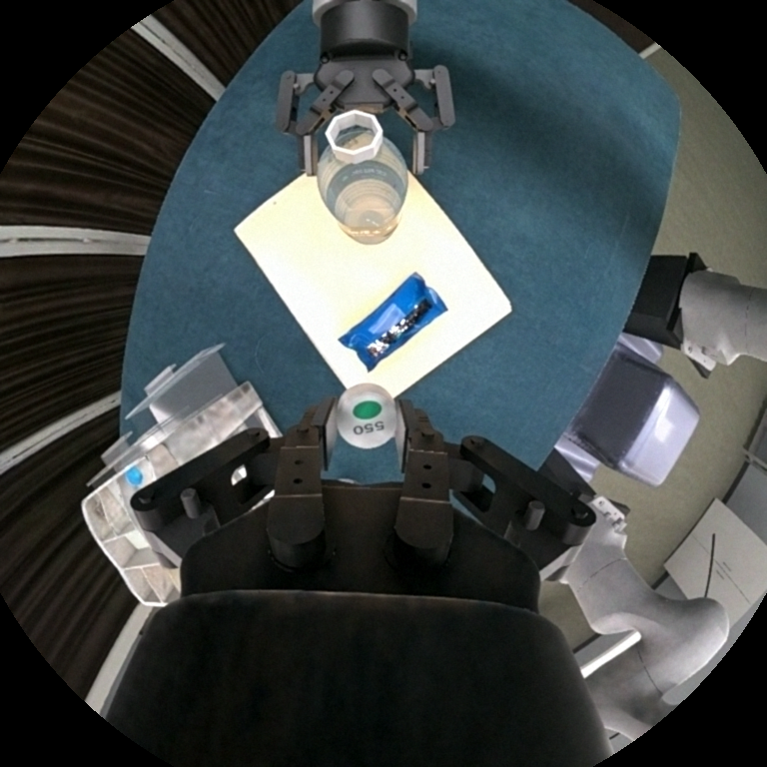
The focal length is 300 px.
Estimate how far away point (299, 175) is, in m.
0.300
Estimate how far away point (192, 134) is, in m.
0.491
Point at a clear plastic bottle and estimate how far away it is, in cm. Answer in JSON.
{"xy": [375, 169], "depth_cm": 13.6}
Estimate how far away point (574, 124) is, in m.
0.259
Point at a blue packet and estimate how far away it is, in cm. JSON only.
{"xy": [398, 314], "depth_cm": 32.8}
